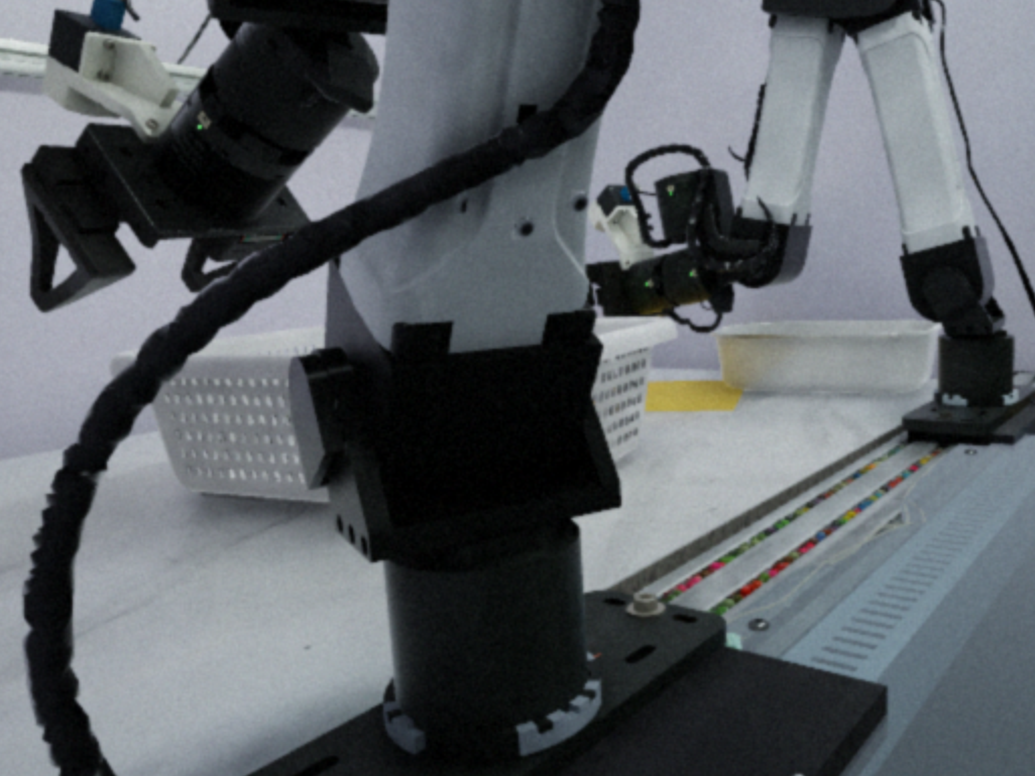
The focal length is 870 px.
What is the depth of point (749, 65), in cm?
118.4
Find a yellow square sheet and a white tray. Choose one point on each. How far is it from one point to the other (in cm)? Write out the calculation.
Yellow square sheet: at (662, 392), depth ≈ 102.5 cm
White tray: at (846, 341), depth ≈ 93.9 cm
Offset across the image ≈ 20.2 cm
Depth offset = 102.5 − 93.9 = 8.6 cm
Distance = √(offset across the image² + depth offset²) = √(20.2² + 8.6²) = 22.0 cm
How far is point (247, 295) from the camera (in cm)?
19.5
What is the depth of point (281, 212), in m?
0.474
